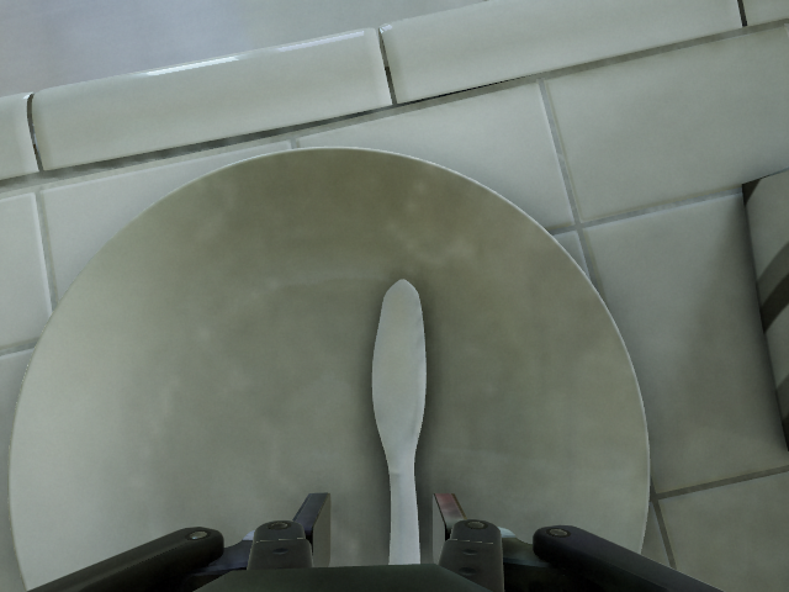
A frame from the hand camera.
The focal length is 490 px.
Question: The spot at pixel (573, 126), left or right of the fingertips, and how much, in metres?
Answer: Right 0.079 m.

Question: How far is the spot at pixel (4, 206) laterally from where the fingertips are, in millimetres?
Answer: Left 162 mm.

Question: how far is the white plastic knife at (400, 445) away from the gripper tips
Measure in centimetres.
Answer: 2.6 cm.

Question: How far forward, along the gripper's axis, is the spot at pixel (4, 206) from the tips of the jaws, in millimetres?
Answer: 31 mm.

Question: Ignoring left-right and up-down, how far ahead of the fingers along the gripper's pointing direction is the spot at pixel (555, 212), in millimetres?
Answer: 25 mm.

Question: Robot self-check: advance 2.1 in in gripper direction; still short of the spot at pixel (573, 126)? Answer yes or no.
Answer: No.

